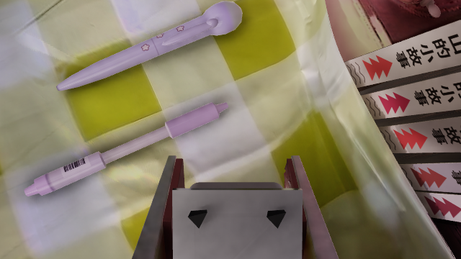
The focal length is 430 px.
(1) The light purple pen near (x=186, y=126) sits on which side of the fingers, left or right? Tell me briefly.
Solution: Left.
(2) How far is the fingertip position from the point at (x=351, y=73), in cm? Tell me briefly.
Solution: My estimate: 10.7cm.
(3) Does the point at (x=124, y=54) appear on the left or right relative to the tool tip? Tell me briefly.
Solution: Left.
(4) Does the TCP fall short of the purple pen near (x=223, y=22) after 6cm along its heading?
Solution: yes
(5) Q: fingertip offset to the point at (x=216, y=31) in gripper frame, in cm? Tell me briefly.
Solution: It's 1.1cm to the left, 3.4cm up and 12.4cm forward.
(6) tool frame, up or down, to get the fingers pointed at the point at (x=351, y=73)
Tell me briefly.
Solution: Shift up.
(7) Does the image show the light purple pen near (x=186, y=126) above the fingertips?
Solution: Yes.
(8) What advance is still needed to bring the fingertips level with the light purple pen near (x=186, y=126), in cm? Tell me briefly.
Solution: Roughly 8.2cm.
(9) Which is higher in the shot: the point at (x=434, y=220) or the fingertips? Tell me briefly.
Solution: The fingertips are higher in the shot.
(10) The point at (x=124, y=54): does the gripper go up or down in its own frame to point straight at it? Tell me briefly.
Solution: The gripper should go up.
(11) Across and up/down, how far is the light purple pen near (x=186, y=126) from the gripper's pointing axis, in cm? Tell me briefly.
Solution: Shift 3.0cm to the left and 1.6cm down.
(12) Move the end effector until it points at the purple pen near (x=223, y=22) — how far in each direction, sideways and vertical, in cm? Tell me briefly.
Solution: About 0.6cm to the left and 4.0cm up.
